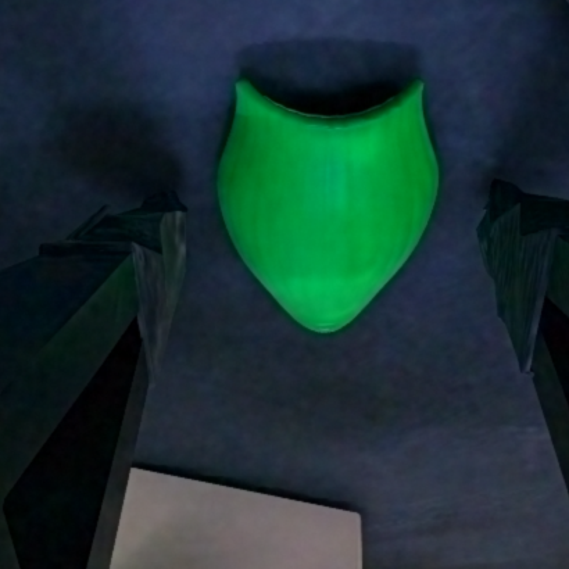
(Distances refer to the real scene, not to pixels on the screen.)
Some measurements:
Q: distance from the spot at (505, 469) to the spot at (312, 82)?
A: 13.4 centimeters
Q: Say which is nearer to the lens: the spot at (67, 566) or the spot at (260, 160).
A: the spot at (67, 566)
Q: Distance of the spot at (505, 469) from the lens?
A: 23.0 centimeters
Q: what is distance between the spot at (179, 146) and the spot at (260, 160)
A: 1.6 centimeters
Q: Length of the straight line joining the spot at (67, 566) and the spot at (185, 372)?
A: 8.8 centimeters
Q: So how far away from us is the spot at (185, 372) in this picture?
A: 19.5 centimeters
Q: Guess how far the spot at (85, 232) is from the lens.
A: 12.6 centimeters
Q: How far away from the viewer does the spot at (179, 146) sit?
A: 14.1 centimeters
